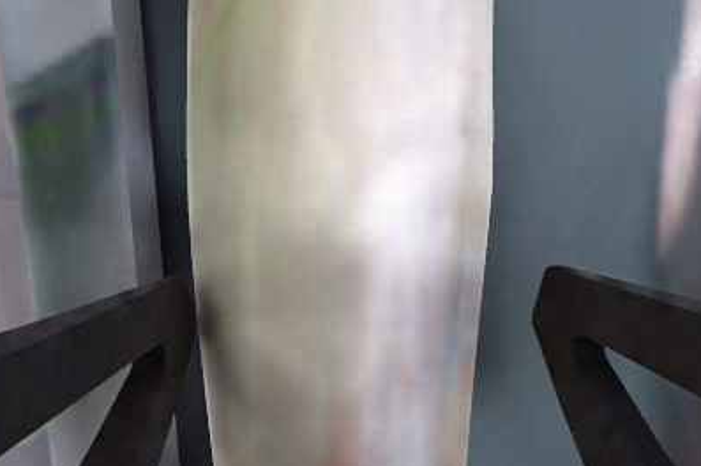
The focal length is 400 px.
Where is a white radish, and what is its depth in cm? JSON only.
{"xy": [382, 237], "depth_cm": 6.2}
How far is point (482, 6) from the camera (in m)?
0.061
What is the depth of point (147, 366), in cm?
7.2
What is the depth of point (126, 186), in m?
0.095
